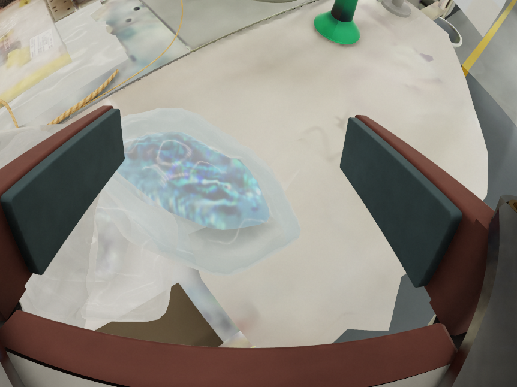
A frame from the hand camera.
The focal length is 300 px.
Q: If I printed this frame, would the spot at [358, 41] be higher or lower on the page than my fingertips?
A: The spot at [358, 41] is higher in the frame.
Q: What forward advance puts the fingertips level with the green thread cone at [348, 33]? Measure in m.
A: Roughly 0.283 meters ahead of the tips.
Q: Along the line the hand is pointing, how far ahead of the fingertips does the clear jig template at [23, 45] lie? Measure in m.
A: Around 0.263 meters forward.
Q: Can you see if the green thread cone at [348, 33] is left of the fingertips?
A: No
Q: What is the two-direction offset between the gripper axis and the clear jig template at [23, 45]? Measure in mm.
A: To line the gripper up with the clear jig template at [23, 45] in its own frame, it should move 310 millimeters left and 43 millimeters up.
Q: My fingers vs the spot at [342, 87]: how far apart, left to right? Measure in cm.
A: It's 12.8 centimeters right.
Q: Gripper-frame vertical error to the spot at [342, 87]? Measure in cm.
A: The gripper's vertical error to the spot at [342, 87], expressed in its own frame, is 2.4 centimeters down.
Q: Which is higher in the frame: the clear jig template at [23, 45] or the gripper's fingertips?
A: In the frame, the clear jig template at [23, 45] appears higher than the gripper's fingertips.
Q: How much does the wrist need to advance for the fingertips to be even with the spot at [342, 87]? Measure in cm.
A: I'd say 22.4 centimeters.
